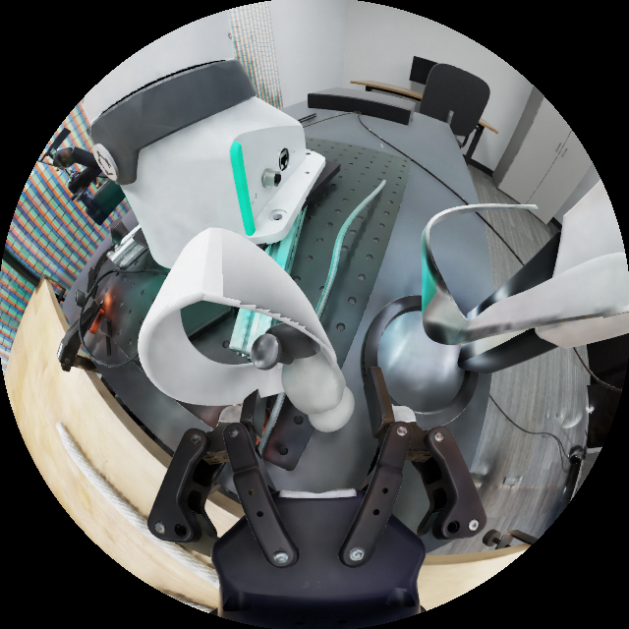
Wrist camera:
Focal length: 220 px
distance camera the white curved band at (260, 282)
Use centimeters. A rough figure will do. It's about 4 centimetres away.
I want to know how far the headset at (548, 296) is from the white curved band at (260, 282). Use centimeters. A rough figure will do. It comes to 10 centimetres.
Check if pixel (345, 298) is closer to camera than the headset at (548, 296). no
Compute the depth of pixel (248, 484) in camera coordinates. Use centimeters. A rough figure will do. Its depth is about 6 centimetres.
